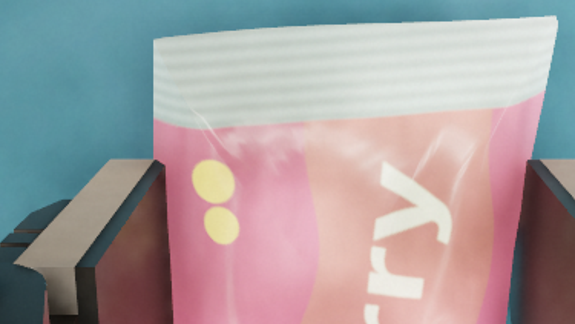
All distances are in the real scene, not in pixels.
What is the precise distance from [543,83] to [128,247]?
0.158 ft

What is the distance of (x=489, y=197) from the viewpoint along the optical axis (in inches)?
3.79

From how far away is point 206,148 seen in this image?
9.7 cm

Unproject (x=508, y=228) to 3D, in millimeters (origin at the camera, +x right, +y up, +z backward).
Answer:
(25, -7, -103)

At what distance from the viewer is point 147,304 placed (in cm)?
9.3

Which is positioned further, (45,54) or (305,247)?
(45,54)

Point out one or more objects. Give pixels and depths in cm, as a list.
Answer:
- pink wrapped candy (295, 226): 9.6 cm

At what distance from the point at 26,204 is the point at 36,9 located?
2.8 centimetres

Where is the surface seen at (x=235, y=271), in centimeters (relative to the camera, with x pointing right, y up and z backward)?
(-0.5, -1.1, -9.8)

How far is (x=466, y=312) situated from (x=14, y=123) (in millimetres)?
72

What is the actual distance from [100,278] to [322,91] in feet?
0.109

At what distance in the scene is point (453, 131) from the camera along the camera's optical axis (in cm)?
9.5

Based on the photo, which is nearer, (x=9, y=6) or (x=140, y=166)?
(x=140, y=166)

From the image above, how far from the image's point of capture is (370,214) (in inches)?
3.76

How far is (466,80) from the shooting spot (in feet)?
0.316

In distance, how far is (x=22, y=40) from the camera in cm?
13.2

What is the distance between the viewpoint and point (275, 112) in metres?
0.096
